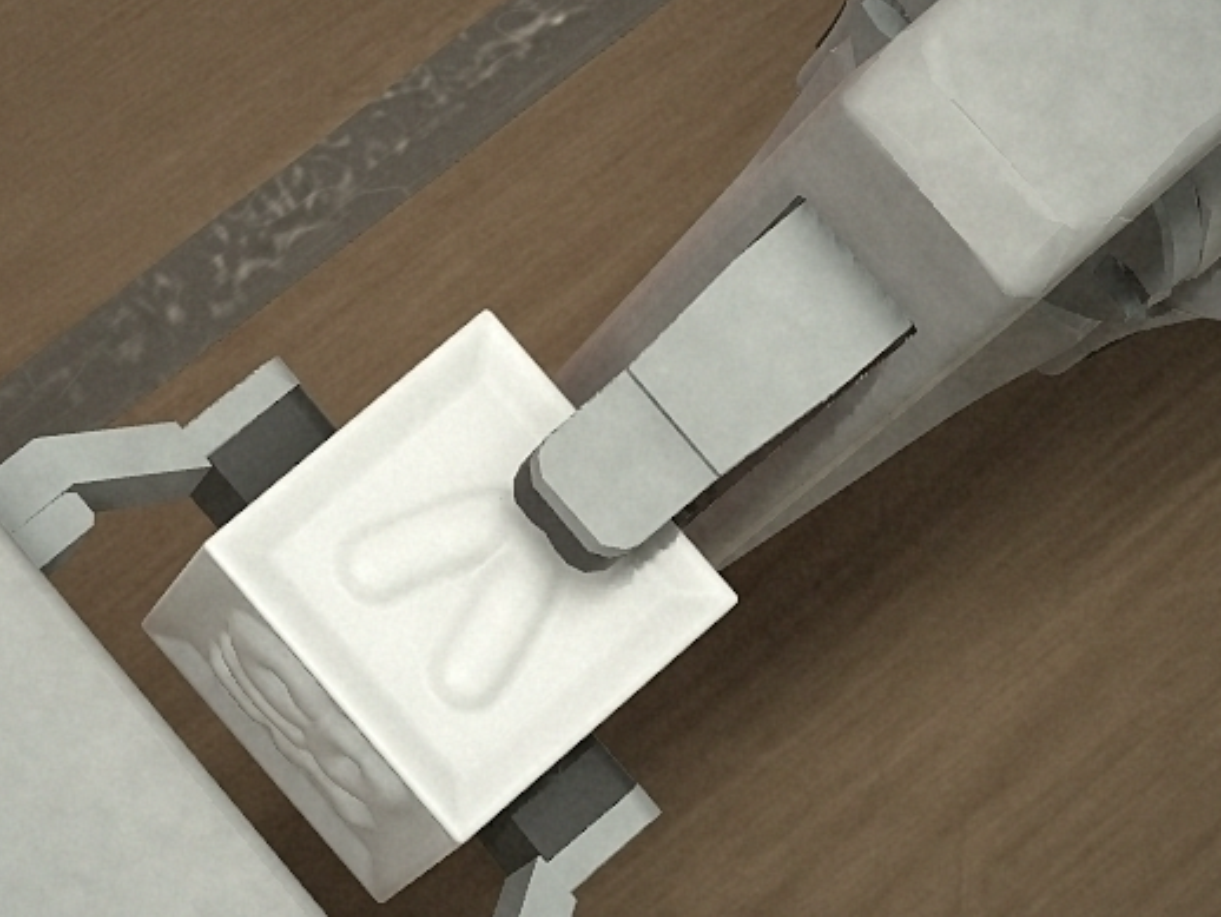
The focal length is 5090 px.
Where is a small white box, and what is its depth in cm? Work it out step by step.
Location: (408, 649)
Edge pixels: (306, 459), (563, 755)
Apparent size = sqrt((563 - 306)^2 + (755 - 459)^2) = 392 px
Physical size: about 5.0 cm
Depth = focal length * physical size / apparent size = 5090 * 5.0 / 392 = 64.9 cm
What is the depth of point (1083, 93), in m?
0.619
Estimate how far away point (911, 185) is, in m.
0.618
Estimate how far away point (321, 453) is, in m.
0.658
